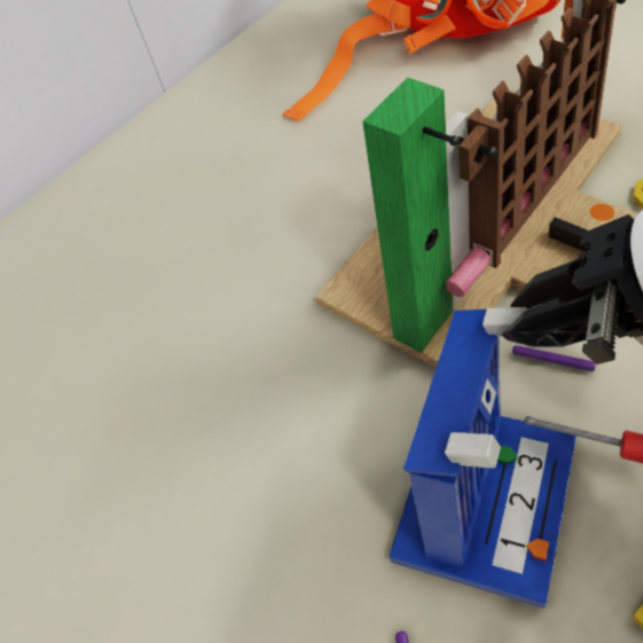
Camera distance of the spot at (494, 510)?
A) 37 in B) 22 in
B) 22 in
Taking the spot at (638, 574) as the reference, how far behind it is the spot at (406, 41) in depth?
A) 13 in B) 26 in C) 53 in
A) 13 in
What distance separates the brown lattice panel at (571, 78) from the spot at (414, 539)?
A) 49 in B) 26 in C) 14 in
C) 14 in
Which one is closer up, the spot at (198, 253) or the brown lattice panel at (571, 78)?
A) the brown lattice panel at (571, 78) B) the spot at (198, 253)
A) the brown lattice panel at (571, 78)
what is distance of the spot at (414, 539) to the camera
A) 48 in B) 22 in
B) 22 in
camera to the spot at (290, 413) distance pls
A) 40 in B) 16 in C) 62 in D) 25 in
D) 25 in
